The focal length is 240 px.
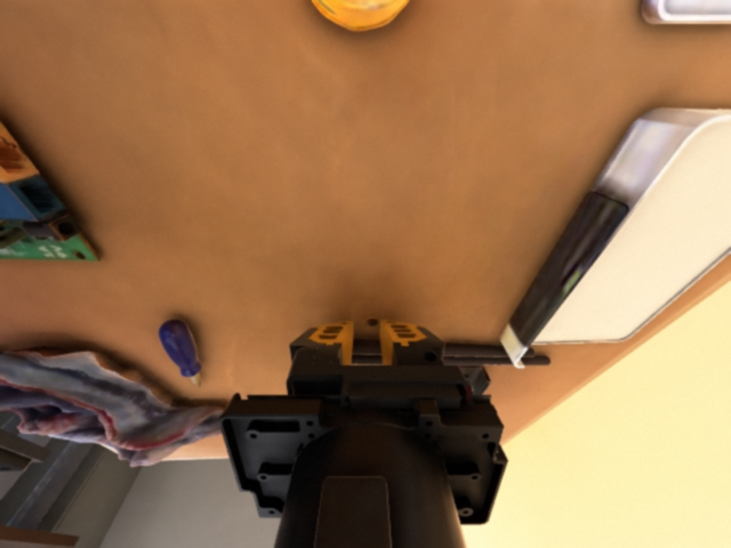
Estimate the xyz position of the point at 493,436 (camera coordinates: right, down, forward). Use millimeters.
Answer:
(44, 56, 84)

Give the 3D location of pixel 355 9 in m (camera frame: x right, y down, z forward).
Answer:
(-0.002, -0.066, 0.061)

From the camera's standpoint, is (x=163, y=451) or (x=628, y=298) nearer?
(x=628, y=298)

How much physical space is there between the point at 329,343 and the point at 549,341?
205mm

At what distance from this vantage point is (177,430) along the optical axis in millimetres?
234

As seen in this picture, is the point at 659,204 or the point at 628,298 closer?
the point at 659,204

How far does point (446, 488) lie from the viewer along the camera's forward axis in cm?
7.5

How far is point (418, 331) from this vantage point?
0.142m

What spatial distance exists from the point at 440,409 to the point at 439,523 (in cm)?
3.1

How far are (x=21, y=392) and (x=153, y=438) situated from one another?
0.330ft

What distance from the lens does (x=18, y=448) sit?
294mm

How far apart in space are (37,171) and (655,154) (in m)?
0.263

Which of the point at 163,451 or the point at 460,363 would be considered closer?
the point at 460,363

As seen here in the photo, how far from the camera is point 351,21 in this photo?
2.93 inches

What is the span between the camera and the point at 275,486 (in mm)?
100

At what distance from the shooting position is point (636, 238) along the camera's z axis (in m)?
0.148

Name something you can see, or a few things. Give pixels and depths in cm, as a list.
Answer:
- long black antenna (489, 351): 20.8 cm
- patterned cloth (81, 379): 19.4 cm
- blue handled screwdriver (183, 347): 17.5 cm

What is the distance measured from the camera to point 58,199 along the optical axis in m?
0.114
